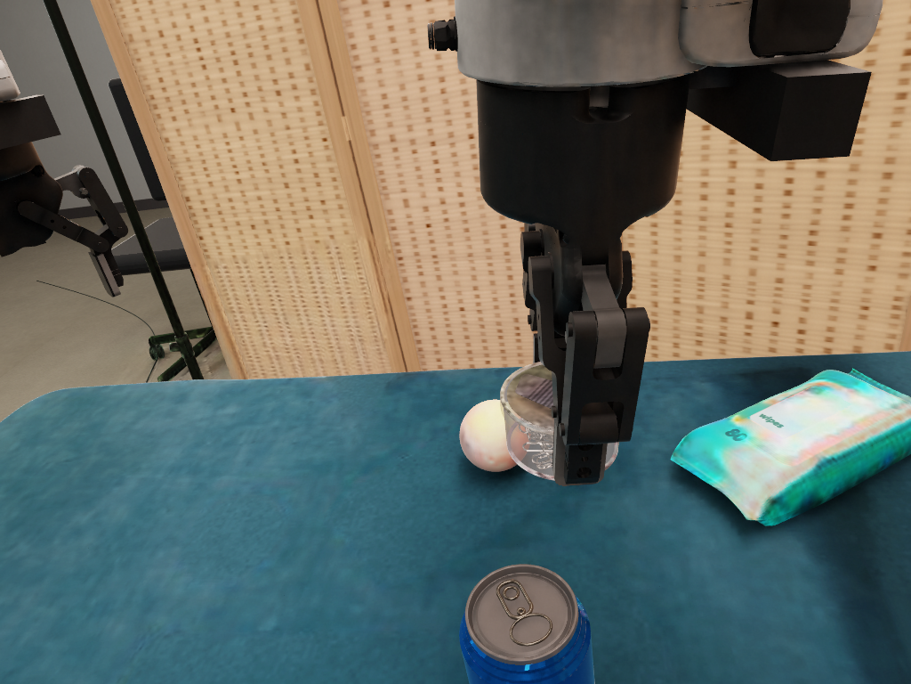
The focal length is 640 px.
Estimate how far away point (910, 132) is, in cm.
92.1
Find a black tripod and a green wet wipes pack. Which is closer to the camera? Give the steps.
Black tripod: at (96, 118), depth ≈ 108.2 cm
Green wet wipes pack: at (810, 446), depth ≈ 49.1 cm
Depths: 49.1 < 108.2
Closer: green wet wipes pack
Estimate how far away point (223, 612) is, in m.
0.488
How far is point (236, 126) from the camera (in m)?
1.304
